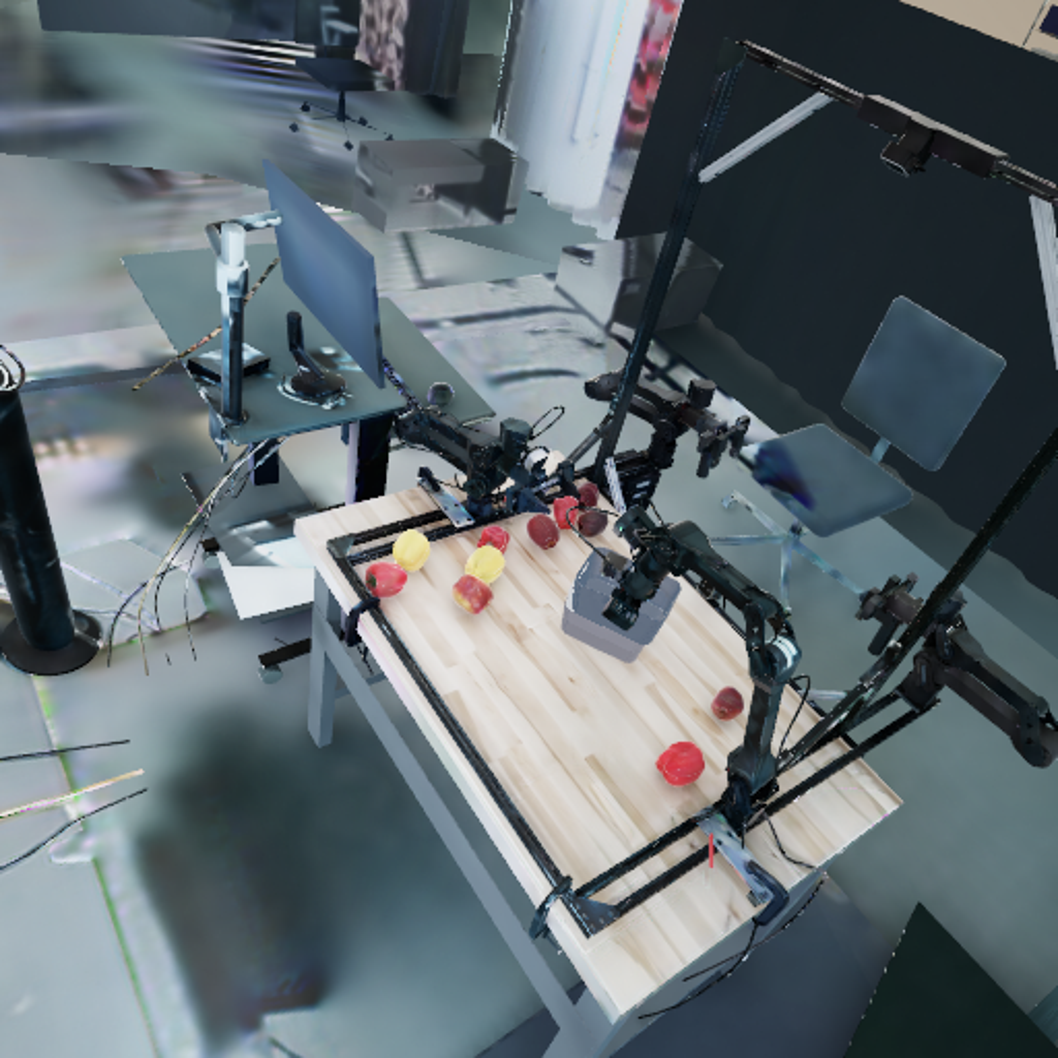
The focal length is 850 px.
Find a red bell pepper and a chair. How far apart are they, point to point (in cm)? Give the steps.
Red bell pepper: at (668, 763), depth ≈ 160.5 cm
Chair: at (802, 470), depth ≈ 319.3 cm
Difference across the image ≈ 100.8 cm
Depth difference = 319.3 - 160.5 = 158.8 cm
Distance = √(difference across the image² + depth difference²) = √(100.8² + 158.8²) = 188.1 cm
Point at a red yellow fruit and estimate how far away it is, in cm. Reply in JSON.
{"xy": [465, 594], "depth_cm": 181.9}
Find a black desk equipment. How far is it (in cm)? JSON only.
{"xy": [304, 385], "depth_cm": 207.2}
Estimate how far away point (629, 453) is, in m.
2.435
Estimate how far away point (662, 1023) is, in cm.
211.0
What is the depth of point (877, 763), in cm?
286.7
